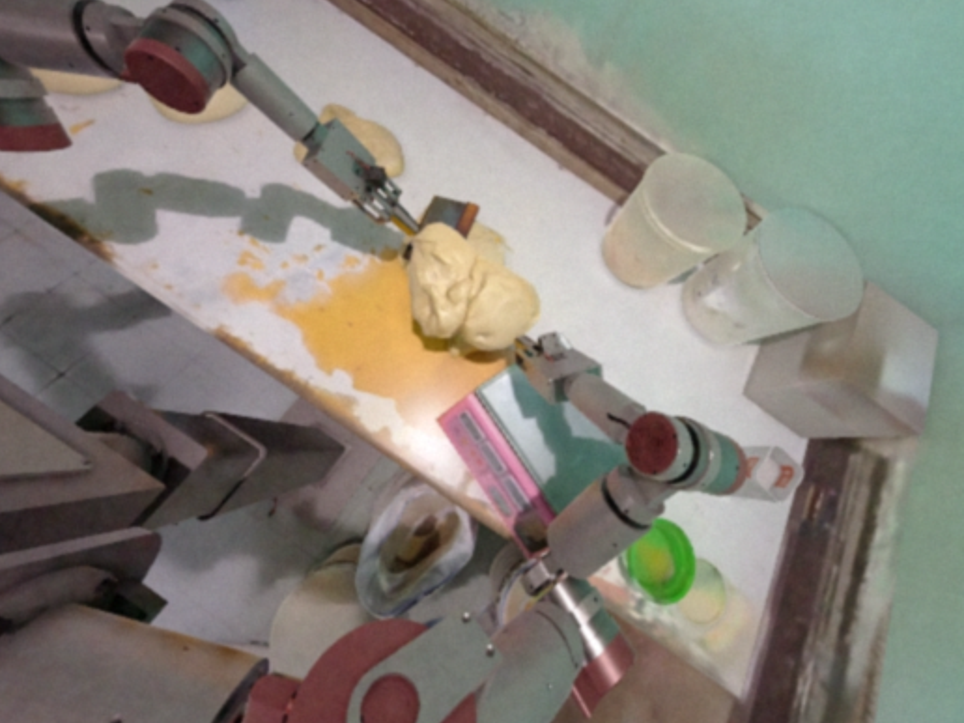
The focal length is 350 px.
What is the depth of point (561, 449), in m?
0.670
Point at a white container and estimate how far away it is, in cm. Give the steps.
Pixel: (744, 299)
Edge pixels: (756, 226), (782, 332)
Size in pixels = sqrt((782 - 756)**2 + (332 - 226)**2) = 109 px
Real size ~ 24.6 cm
Distance = focal length * real size / size in pixels = 350 * 24.6 / 109 = 79.0 cm
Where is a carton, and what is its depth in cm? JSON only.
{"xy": [875, 352], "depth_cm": 74.6}
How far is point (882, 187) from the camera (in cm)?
69.5
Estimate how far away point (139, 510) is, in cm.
35.6
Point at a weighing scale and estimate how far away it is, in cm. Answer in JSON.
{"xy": [482, 462], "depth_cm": 69.7}
